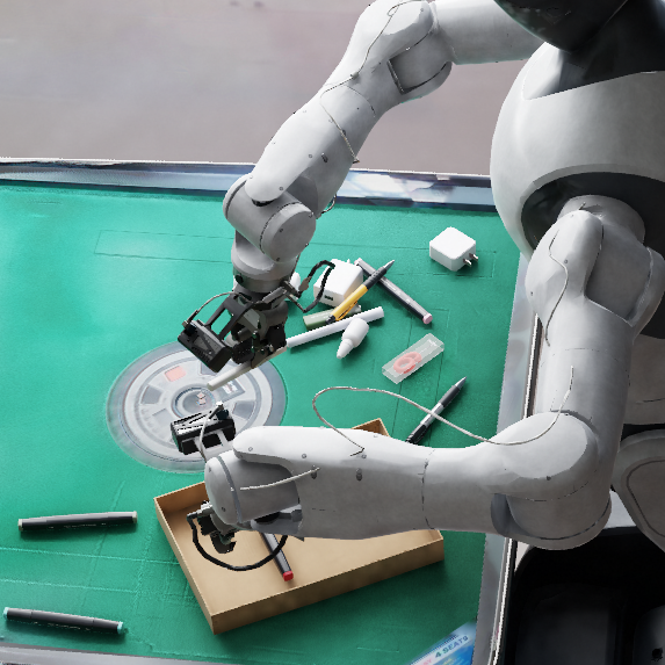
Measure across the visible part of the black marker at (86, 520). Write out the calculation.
Physical span ≈ 15.4 cm
Edges: (18, 525), (137, 517)
Span in the image = sqrt((137 - 18)^2 + (525 - 517)^2) = 119 px
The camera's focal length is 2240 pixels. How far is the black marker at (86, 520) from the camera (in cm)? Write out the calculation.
Distance from the camera = focal length * physical span / span in the image = 2240 * 15.4 / 119 = 289.9 cm
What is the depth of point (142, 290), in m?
3.186
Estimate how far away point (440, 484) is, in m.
2.219
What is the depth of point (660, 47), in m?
2.434
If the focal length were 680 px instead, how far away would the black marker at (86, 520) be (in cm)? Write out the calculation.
Distance from the camera = focal length * physical span / span in the image = 680 * 15.4 / 119 = 88.0 cm
